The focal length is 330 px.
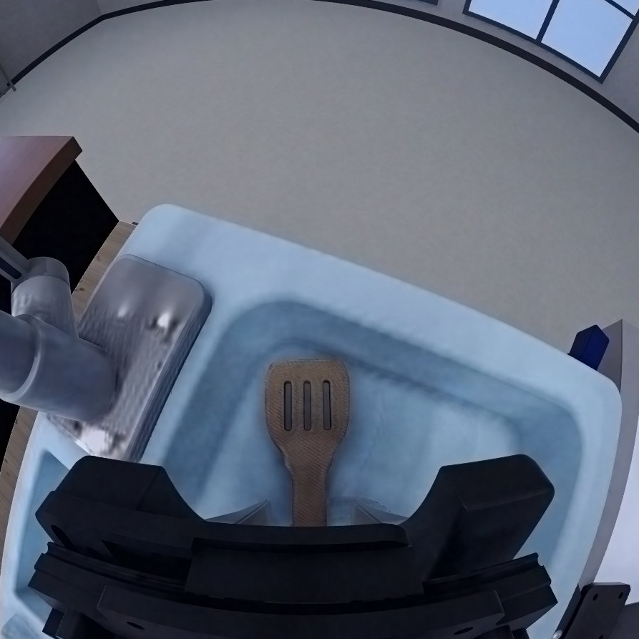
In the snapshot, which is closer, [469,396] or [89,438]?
[89,438]

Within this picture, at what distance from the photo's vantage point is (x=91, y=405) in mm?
92

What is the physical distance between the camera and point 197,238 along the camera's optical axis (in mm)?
137

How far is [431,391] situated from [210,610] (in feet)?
0.534

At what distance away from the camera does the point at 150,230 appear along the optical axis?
13.9 cm

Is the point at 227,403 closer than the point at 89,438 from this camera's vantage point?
No

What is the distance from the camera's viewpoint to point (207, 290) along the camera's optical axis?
0.126 meters

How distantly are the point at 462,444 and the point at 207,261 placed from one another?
0.528 feet

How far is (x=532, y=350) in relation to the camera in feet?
0.401

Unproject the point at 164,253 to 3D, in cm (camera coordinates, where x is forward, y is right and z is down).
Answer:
(13.5, -7.0, -3.0)

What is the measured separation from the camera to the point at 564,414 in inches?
4.70

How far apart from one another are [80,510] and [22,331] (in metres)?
0.061

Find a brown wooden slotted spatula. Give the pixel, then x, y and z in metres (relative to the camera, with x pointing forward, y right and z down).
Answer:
(316,454), at (0.153, -0.001, 0.066)

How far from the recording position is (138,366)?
10.8 cm

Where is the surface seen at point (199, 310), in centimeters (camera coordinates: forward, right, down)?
(11.7, -4.5, -0.4)

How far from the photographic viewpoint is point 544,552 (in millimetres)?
96

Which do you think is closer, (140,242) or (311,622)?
(311,622)
